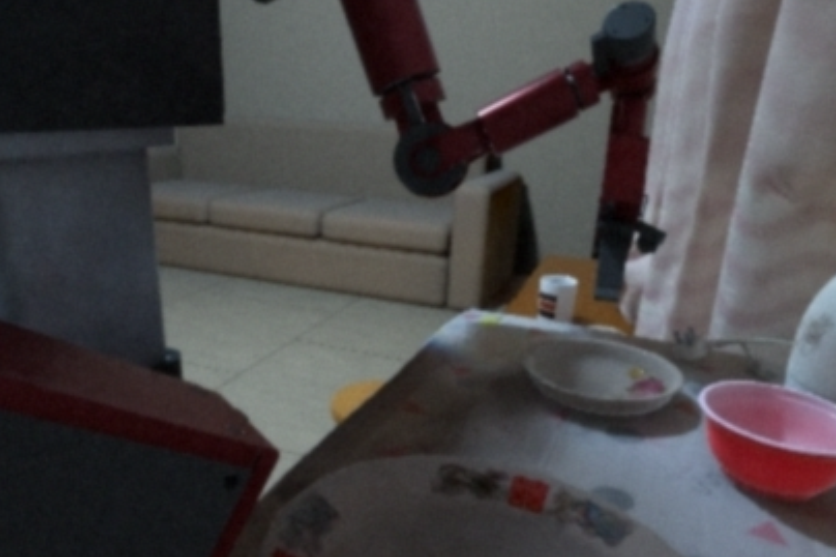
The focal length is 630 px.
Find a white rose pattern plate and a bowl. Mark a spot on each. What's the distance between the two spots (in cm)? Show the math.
White rose pattern plate: at (561, 359), depth ≈ 69.7 cm
Bowl: at (777, 450), depth ≈ 44.6 cm
Offset across the image ≈ 10.0 cm
Depth offset = 69.7 - 44.6 = 25.1 cm
Total distance = sqrt(offset across the image^2 + depth offset^2) = sqrt(10.0^2 + 25.1^2) = 27.0 cm
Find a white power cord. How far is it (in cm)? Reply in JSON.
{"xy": [698, 348], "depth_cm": 71.0}
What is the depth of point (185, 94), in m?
0.498
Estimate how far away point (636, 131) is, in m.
0.760
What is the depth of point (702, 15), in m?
0.977
